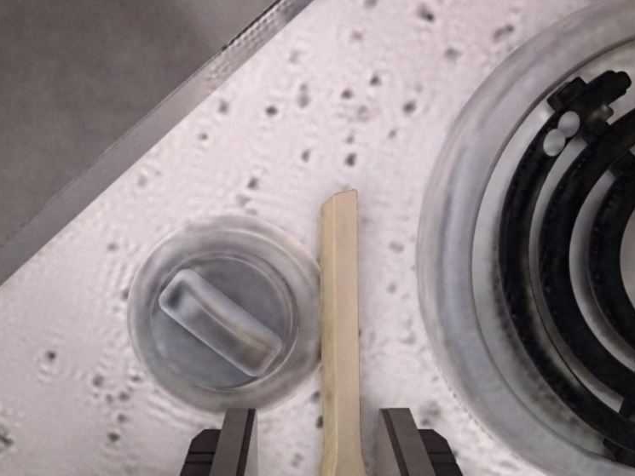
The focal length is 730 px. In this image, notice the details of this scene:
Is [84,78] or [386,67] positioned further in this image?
[84,78]

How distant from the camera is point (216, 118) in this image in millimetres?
188

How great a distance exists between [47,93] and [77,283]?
64.9 cm

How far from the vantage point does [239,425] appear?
6.20 inches

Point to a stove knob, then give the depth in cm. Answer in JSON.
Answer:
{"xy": [219, 333], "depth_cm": 17.3}

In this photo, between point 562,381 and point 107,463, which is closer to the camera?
point 562,381

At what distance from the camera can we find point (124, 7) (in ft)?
2.515

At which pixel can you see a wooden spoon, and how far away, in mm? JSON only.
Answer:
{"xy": [341, 372], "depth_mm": 184}

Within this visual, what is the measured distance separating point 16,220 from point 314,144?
27.09 inches

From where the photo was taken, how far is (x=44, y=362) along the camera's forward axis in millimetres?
195

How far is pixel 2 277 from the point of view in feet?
1.062

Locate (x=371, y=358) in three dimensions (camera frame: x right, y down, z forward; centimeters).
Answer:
(1.4, 3.3, 19.6)

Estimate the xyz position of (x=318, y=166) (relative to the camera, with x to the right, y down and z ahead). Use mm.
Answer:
(0, -19, 190)

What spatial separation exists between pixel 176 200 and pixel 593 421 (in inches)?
4.67

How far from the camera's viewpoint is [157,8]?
76.7cm

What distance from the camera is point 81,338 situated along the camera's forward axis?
194 mm

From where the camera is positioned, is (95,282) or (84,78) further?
(84,78)

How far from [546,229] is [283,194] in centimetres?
6.6

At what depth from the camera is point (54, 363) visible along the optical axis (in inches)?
7.67
